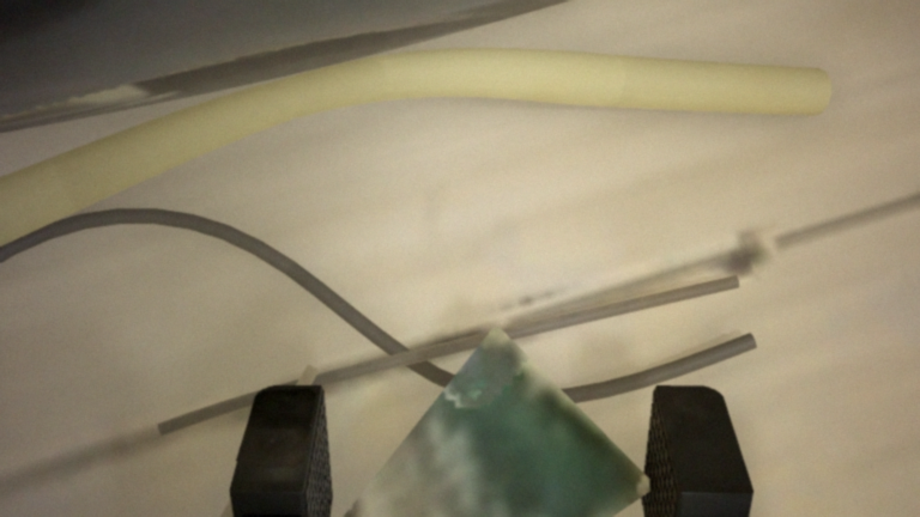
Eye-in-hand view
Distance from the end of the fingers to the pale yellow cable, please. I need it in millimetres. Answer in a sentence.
Measured at the fingertips, my distance to the pale yellow cable is 52mm.
